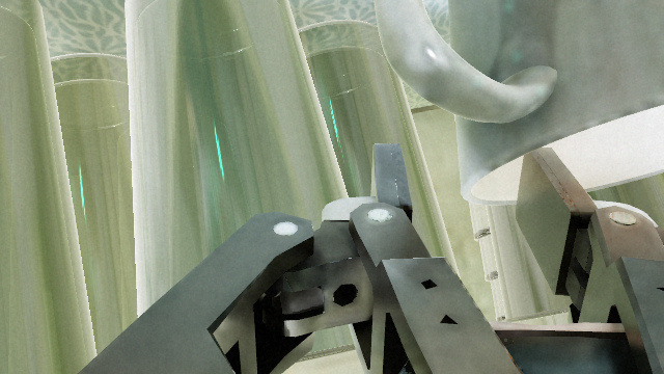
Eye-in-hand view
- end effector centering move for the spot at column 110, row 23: 119 mm to the left; 23 mm up
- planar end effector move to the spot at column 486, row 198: 14 mm to the right; 17 mm down
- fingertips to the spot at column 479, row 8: 45 mm
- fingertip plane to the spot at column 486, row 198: 22 mm
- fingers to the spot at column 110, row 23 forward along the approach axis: 90 mm
